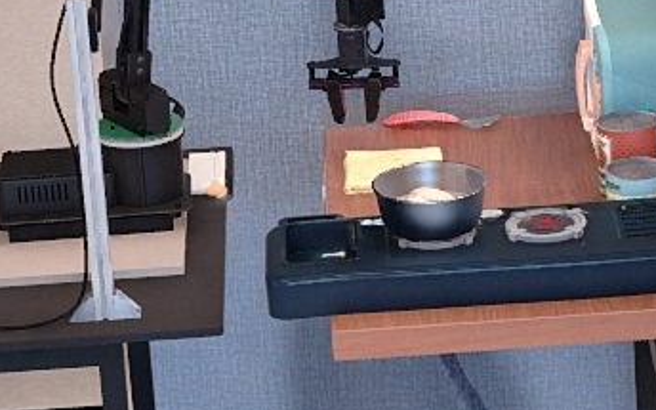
Q1. Need depth of the red handled utensil at [475, 123] from the camera. I need it in m. No need to be exact.
A1. About 4.9 metres.

Q2. From the metal bowl at [401, 212], how far is the red handled utensil at [475, 123], in m? No need to be exact.
A2. About 0.5 metres.

Q3. Tell me how far into the scene the surface at [470, 317] sits, measured from the camera. I need it in m. No need to be exact.
A3. About 4.4 metres.

Q4. Checking: how far is the metal bowl at [401, 212] from my camera right now, in m? No need to be exact.
A4. About 4.4 metres.

Q5. How far into the scene is the dark blue toy stove at [357, 248], counting from the camera, in m? No need to be exact.
A5. About 4.5 metres.

Q6. what is distance between the surface at [569, 277] and the surface at [88, 264]
I need it in m. No need to be exact.
A6. About 0.5 metres.

Q7. What's the distance to the surface at [552, 231] from the camera position, in m? No need to be exact.
A7. About 4.4 metres.

